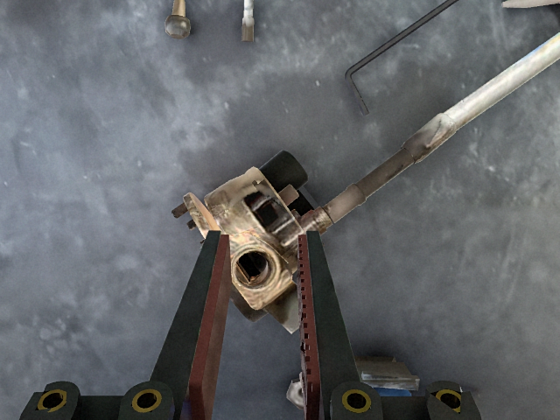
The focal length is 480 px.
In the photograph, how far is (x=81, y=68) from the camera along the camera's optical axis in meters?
0.257

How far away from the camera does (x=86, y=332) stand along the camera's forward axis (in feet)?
0.892

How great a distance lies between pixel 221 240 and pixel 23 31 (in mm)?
177

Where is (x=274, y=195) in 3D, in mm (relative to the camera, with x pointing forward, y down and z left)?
(213, -6, 3)

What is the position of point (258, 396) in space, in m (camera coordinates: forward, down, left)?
(0.277, 0.107, 0.012)

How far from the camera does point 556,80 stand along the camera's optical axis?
25.9 centimetres

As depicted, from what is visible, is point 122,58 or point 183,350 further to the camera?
point 122,58

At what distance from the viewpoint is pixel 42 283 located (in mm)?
269

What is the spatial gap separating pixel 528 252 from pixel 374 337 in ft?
0.322

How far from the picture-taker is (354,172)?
0.263 metres

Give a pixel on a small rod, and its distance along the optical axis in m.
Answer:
(178, 19), 0.242 m

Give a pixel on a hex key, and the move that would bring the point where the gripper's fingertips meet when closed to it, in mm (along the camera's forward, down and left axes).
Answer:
(419, 23), offset (75, -116, -79)

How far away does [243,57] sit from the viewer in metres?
0.257

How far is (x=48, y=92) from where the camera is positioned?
25.8 cm

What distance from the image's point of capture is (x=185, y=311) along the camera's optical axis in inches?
5.26

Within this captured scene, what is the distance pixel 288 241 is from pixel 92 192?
0.390 ft

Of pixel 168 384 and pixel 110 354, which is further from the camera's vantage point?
pixel 110 354

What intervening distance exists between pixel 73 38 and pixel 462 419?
0.253m

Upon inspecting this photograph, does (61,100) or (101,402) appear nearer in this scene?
(101,402)

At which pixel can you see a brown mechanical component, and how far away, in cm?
(262, 220), 21.1 cm
